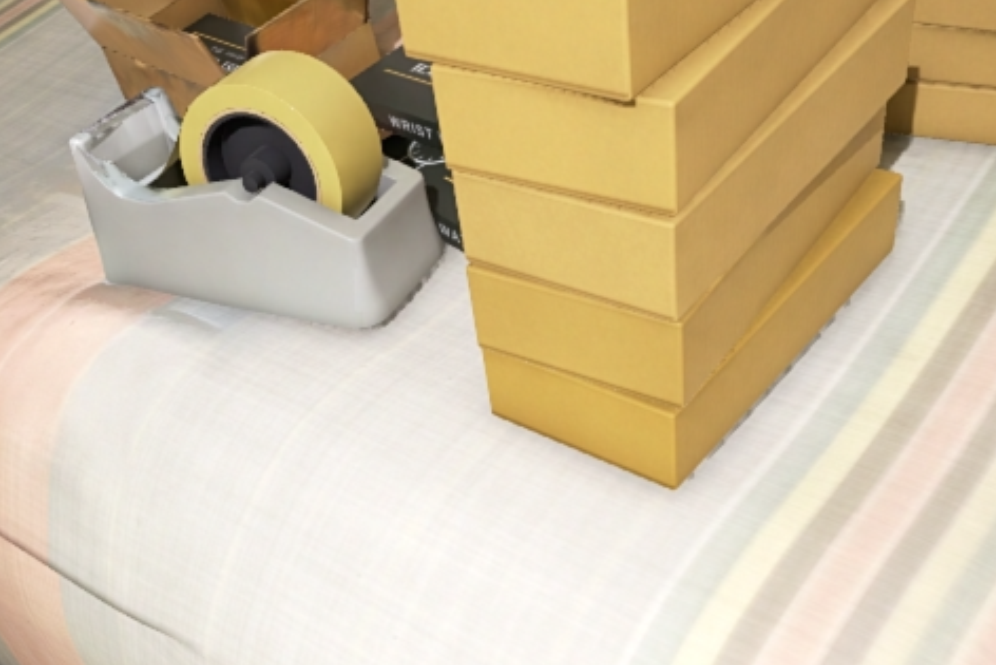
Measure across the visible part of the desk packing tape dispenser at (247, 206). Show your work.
True size ≈ 21.7 cm
Opposite edges: (78, 173), (442, 246)
Size in the image = √((442 - 78)² + (246 - 173)²) = 371 px
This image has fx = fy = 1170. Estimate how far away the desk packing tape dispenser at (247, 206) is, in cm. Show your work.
Depth = focal length · true size / size in the image = 1170 · 21.7 / 371 = 68.4 cm
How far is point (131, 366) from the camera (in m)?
0.660
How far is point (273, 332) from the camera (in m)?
0.659
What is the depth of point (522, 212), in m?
0.474
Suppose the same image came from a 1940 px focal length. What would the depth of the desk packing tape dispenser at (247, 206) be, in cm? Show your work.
Depth = focal length · true size / size in the image = 1940 · 21.7 / 371 = 113.5 cm
